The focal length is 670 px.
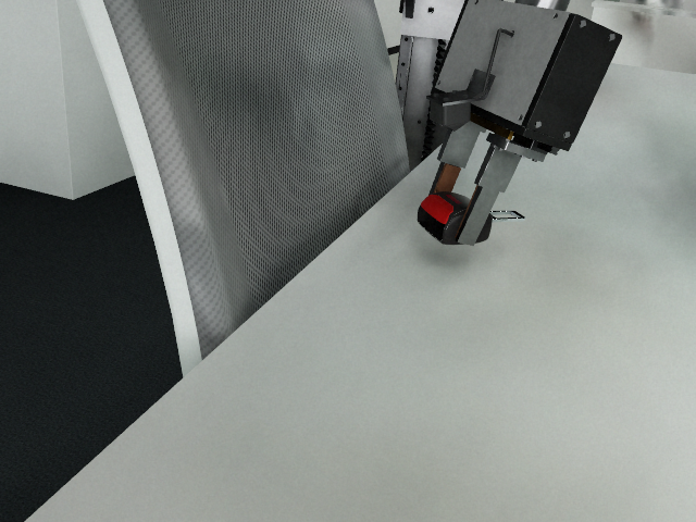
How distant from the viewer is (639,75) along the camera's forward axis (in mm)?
1801

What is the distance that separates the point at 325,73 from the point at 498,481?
0.475 meters

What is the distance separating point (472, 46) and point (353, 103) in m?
0.212

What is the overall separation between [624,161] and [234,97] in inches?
24.21

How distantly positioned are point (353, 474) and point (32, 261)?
80.96 inches

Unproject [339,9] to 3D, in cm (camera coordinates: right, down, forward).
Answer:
(-0.9, -26.9, 71.5)

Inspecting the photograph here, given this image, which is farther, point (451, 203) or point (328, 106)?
point (328, 106)

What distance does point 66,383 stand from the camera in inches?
61.55

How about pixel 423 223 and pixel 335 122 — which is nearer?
pixel 423 223

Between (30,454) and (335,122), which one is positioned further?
(30,454)

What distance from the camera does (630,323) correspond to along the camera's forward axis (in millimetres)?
483

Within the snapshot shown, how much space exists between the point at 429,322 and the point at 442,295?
0.045m

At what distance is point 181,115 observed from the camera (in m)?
0.412

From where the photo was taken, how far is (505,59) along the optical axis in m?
0.483

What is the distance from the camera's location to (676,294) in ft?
1.761

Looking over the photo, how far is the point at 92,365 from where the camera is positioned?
163.5 centimetres

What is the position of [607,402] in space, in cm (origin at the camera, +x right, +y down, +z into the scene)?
(15.1, 8.3, 38.9)

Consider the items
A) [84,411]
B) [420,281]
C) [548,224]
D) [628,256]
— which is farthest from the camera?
[84,411]

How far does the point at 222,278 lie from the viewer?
431 millimetres

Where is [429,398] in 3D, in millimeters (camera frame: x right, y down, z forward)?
(46, 78, 377)

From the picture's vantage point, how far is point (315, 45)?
67.4 cm

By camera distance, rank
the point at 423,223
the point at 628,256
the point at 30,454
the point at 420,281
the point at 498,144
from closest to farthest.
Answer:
the point at 498,144 < the point at 420,281 < the point at 423,223 < the point at 628,256 < the point at 30,454

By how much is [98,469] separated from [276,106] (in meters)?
0.372
